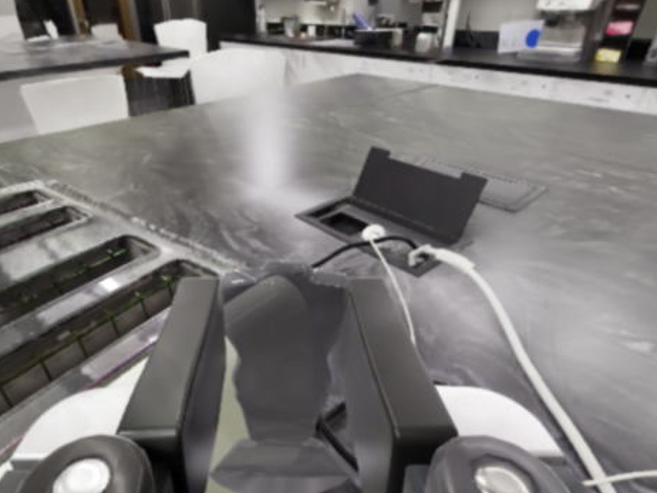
How far is the dark outlet cover lid @ (431, 208) from where the picture was taken?
(1) 948 mm
(2) 638 mm
(3) 1408 mm
(4) 430 mm
Answer:
2
Any idea how far the dark outlet cover lid @ (431, 208) is from the white cable @ (572, 432)?
(1) 662 mm
(2) 362 mm
(3) 198 mm
(4) 108 mm
Answer:
2
So how much further back is pixel (39, 156) than the white cable @ (572, 432), then?
(1) 938 mm
(2) 528 mm
Answer:
2
Depth of pixel (414, 128) from the viewer?
(1) 1718 mm
(2) 1084 mm
Answer:
2
I want to know how far pixel (572, 145) is from the camera.
(1) 459 mm
(2) 983 mm
Answer:
2
farther from camera: pixel (543, 182) or pixel (378, 320)?
(1) pixel (378, 320)
(2) pixel (543, 182)
Answer:
2
How far is pixel (43, 407) from where the picture was taken?
(1) 136 mm
(2) 29 mm
(3) 294 mm
(4) 63 mm
Answer:
1
Distance, pixel (543, 182) to pixel (147, 236)?
(1) 7640 mm
(2) 3507 mm
(3) 1610 mm
(4) 739 mm
Answer:
4
